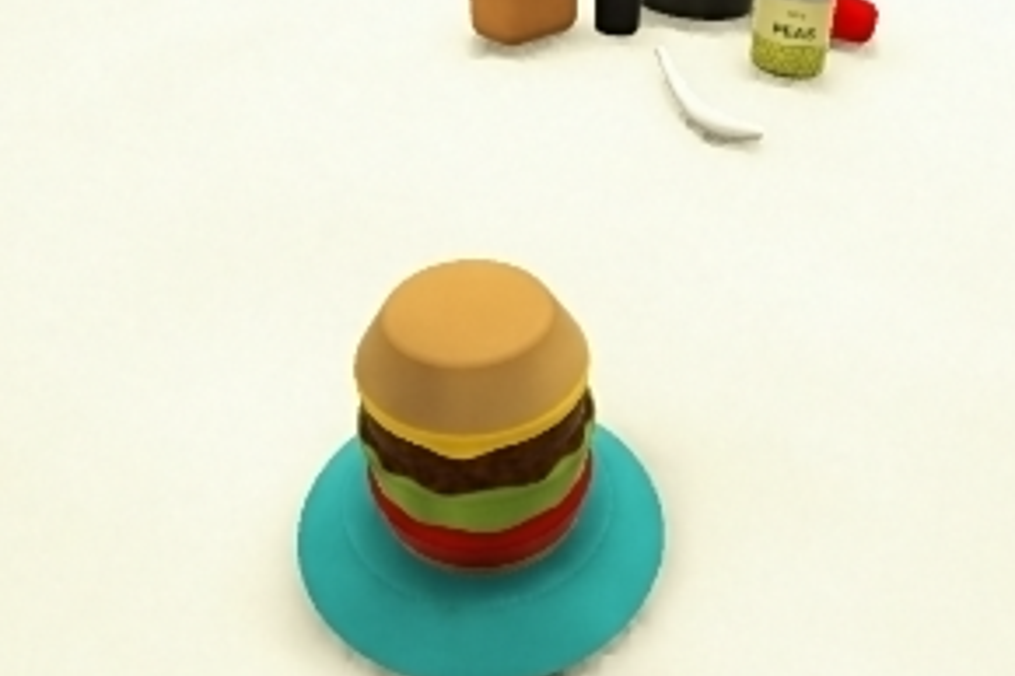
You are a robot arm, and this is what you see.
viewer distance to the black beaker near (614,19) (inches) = 18
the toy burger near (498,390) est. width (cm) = 5
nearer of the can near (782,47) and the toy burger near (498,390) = toy burger
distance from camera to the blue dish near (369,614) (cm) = 19
